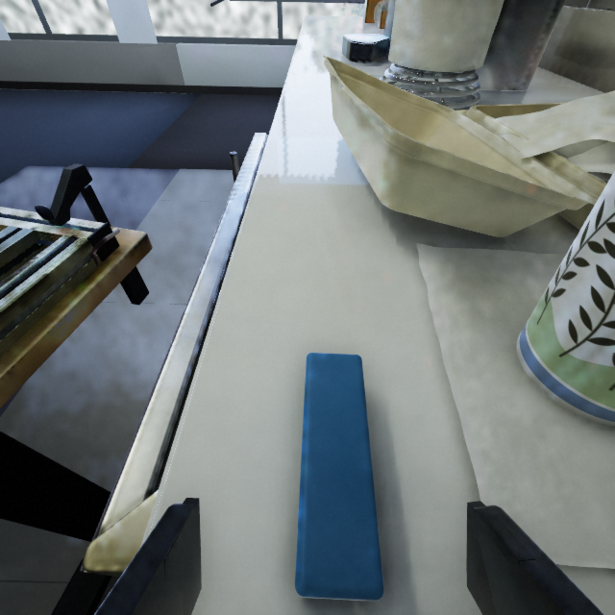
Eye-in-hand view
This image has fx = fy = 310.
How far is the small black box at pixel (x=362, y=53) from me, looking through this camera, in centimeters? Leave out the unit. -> 70.6
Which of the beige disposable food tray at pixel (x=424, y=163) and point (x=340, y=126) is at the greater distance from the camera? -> point (x=340, y=126)
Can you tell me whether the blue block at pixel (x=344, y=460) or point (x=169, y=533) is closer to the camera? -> point (x=169, y=533)
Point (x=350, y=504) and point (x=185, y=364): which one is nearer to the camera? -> point (x=350, y=504)
